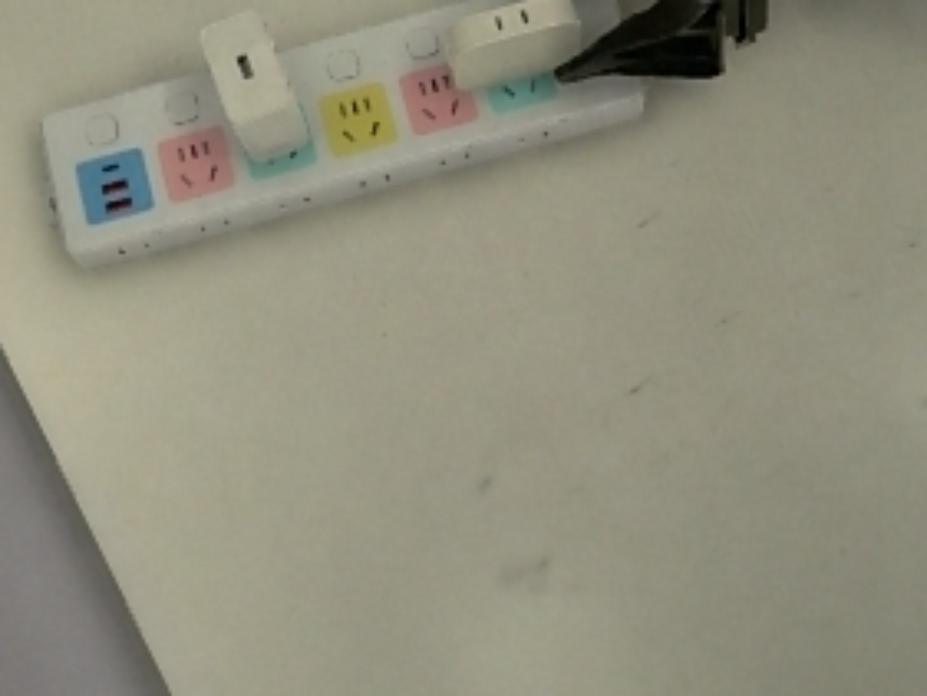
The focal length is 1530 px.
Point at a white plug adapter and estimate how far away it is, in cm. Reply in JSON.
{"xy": [549, 31], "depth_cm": 73.4}
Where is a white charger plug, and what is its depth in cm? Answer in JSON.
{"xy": [252, 47], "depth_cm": 72.9}
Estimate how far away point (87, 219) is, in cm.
76.4
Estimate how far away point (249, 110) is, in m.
0.72
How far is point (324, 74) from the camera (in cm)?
78.5
